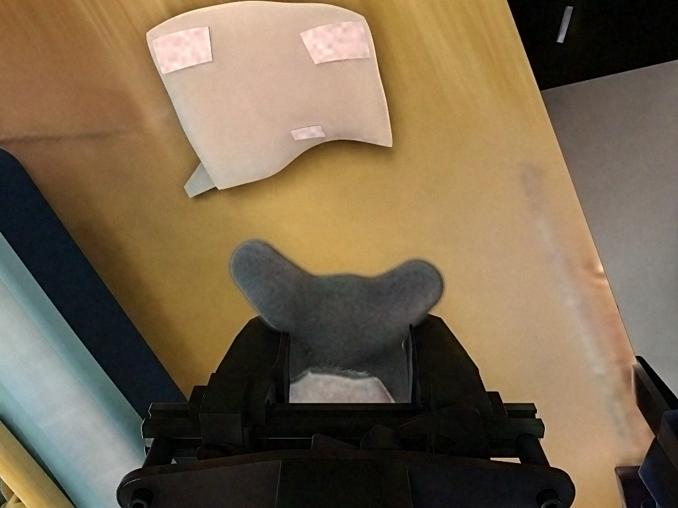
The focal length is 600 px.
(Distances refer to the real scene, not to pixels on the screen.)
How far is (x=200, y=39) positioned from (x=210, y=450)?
129 mm

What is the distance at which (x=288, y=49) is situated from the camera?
19.5 cm

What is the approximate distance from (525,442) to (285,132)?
12.4 cm

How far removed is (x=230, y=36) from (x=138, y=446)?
0.433ft

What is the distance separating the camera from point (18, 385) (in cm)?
16.9

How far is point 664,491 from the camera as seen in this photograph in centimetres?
22.6

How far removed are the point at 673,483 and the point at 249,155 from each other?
0.643ft

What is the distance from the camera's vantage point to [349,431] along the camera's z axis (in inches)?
5.85

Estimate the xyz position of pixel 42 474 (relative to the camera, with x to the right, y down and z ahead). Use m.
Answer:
(-0.088, 0.066, 0.178)

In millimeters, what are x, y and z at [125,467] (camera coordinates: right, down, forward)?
(-65, 65, 181)

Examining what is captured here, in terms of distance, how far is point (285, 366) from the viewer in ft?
0.535

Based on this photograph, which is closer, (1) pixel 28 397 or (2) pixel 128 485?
(2) pixel 128 485

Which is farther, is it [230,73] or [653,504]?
[653,504]

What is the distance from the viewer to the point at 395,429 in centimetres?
13.8

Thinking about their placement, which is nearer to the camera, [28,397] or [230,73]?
[28,397]

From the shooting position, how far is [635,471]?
0.281 meters

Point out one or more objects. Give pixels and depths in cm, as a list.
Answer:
- gray plush mouse [319,315]: 17.4 cm

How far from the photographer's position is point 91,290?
233mm
